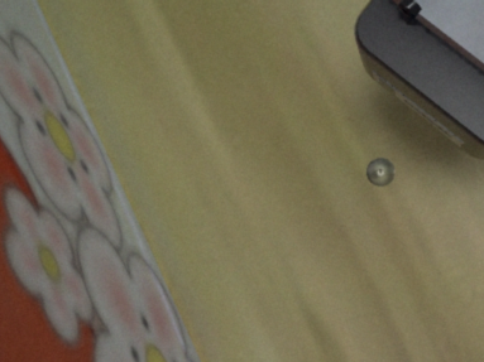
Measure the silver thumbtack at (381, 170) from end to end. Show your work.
Real size: about 1.0 cm
Opposite edges: (370, 182), (390, 162)
Apparent size = sqrt((390 - 370)^2 + (182 - 162)^2) = 28 px
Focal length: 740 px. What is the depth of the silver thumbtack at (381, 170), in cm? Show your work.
Depth = focal length * real size / apparent size = 740 * 1.0 / 28 = 26.4 cm
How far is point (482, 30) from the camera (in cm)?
14.0
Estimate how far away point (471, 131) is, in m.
0.146
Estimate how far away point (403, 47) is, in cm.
14.9
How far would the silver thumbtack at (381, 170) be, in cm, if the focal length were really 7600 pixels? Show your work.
Depth = focal length * real size / apparent size = 7600 * 1.0 / 28 = 271.4 cm
